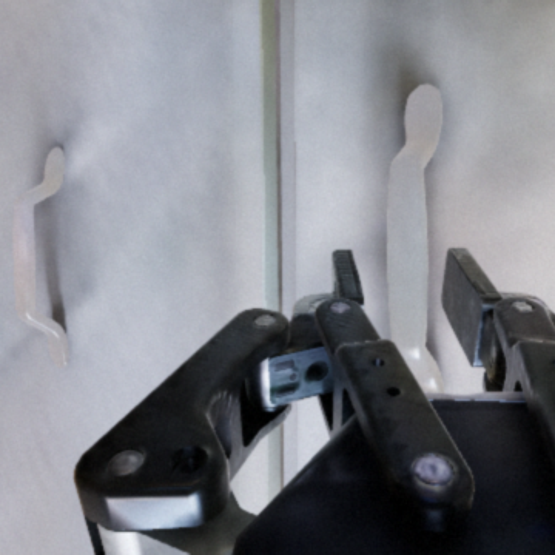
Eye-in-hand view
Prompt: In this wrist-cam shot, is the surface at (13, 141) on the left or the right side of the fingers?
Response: Left, that's it.

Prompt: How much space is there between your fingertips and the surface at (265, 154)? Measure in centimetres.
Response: The gap is 10.1 centimetres.

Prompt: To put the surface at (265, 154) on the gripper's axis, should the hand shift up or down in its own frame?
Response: Move the gripper up.

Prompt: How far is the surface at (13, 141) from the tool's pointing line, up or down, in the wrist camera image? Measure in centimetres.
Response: About 1.0 centimetres up.

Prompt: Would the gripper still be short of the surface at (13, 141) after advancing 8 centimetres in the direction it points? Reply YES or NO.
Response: YES.

